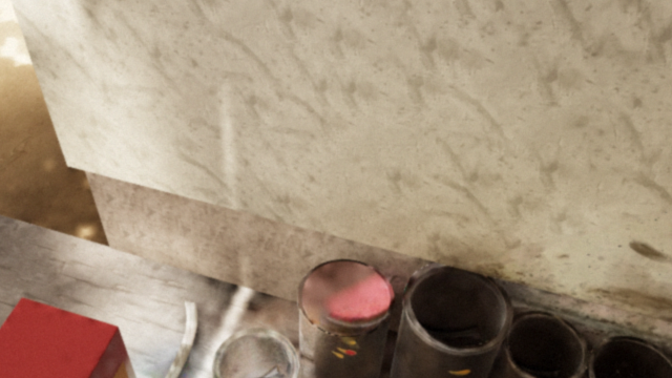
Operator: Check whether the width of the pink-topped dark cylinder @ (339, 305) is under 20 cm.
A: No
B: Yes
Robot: B
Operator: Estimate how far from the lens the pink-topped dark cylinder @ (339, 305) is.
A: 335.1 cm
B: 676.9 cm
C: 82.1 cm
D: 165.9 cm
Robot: C
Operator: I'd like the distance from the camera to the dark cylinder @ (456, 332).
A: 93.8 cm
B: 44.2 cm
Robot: A
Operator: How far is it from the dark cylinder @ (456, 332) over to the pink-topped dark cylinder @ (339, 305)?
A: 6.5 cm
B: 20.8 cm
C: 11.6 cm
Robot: B
